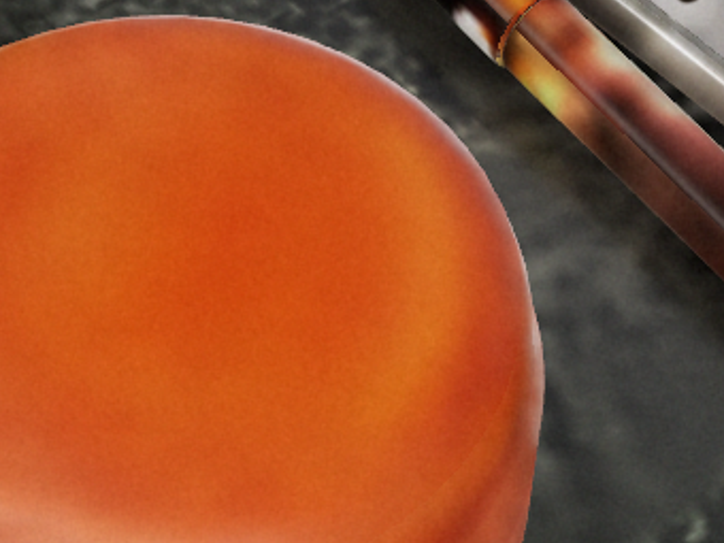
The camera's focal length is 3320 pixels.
[request] Under 30 centimeters from the camera, the marker @ (722, 196)? Return a boolean.
[reply] False
[request] Looking at this photo, would you say the spot at pixel (305, 256) is nearer to the camera than the spot at pixel (578, 356)? Return a boolean.
[reply] True
[request] Depth to the spot at pixel (273, 426), please. Measure in centimeters. No need to be exact.
[reply] 30 centimeters
